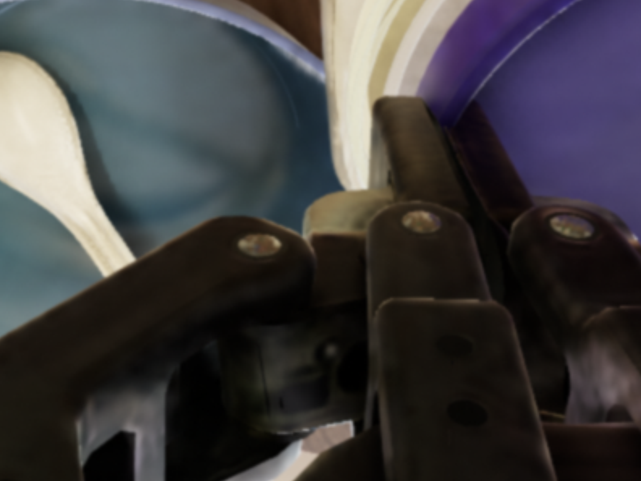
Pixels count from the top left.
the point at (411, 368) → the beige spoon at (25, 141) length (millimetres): 259
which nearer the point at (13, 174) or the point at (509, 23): point at (509, 23)
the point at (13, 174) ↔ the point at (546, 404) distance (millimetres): 241
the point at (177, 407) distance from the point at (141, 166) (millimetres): 257
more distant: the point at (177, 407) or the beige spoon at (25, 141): beige spoon at (25, 141)
